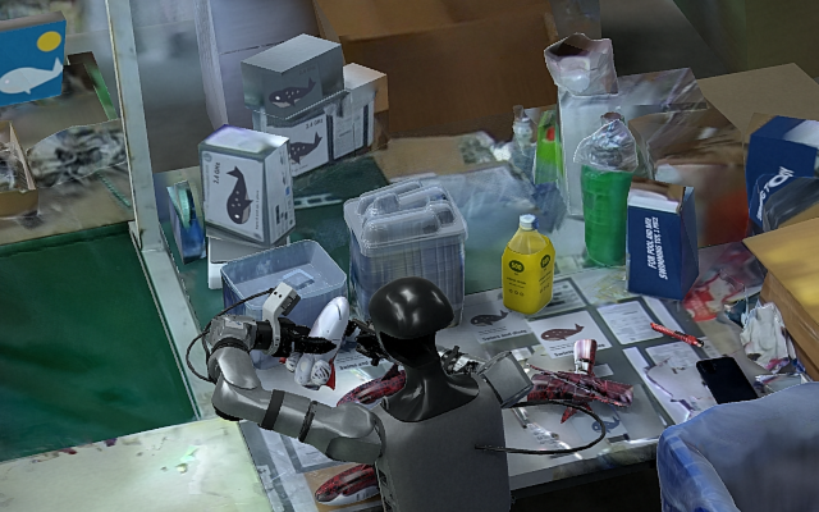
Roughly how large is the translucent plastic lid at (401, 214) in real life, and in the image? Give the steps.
Physical size ≈ 21.4 cm
Edge pixels: (348, 223), (456, 205)
Size in pixels = √((456 − 348)² + (223 − 205)²) = 109 px
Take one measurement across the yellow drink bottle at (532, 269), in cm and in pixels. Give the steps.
Physical size ≈ 10.8 cm
Edge pixels: (501, 267), (554, 271)
Size in pixels = √((554 − 501)² + (271 − 267)²) = 53 px
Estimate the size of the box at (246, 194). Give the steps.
Physical size ≈ 24.3 cm
Edge pixels: (242, 128), (250, 246)
Size in pixels = √((250 − 242)² + (246 − 128)²) = 118 px
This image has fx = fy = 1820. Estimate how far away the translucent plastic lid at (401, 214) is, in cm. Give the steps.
Depth = focal length × physical size ÷ size in pixels = 1820 × 21.4 ÷ 109 = 357.3 cm
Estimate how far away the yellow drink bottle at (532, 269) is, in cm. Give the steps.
Depth = focal length × physical size ÷ size in pixels = 1820 × 10.8 ÷ 53 = 370.9 cm
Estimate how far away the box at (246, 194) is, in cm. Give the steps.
Depth = focal length × physical size ÷ size in pixels = 1820 × 24.3 ÷ 118 = 374.8 cm
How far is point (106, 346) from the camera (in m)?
3.580
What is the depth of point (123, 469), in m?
3.207
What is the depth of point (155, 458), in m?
3.225
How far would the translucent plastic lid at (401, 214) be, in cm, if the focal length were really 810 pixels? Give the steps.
Depth = focal length × physical size ÷ size in pixels = 810 × 21.4 ÷ 109 = 159.0 cm
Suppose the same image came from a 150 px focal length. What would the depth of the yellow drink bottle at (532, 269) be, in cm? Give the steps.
Depth = focal length × physical size ÷ size in pixels = 150 × 10.8 ÷ 53 = 30.6 cm
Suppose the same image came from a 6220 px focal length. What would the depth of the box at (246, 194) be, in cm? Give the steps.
Depth = focal length × physical size ÷ size in pixels = 6220 × 24.3 ÷ 118 = 1280.9 cm
